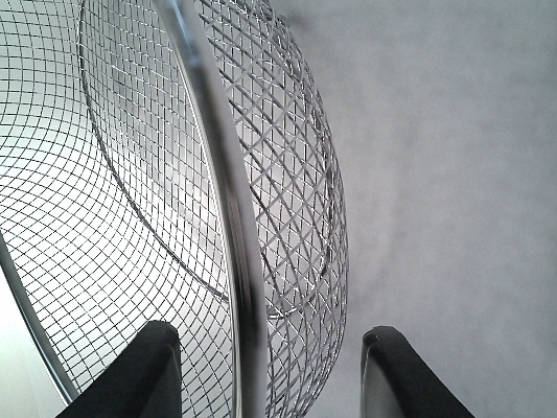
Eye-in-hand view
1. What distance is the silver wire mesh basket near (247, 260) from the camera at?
12.0 centimeters.
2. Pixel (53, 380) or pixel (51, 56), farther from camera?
Pixel (51, 56).
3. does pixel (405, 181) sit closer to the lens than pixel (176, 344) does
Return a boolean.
False
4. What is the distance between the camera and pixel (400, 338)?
11.6 centimeters.
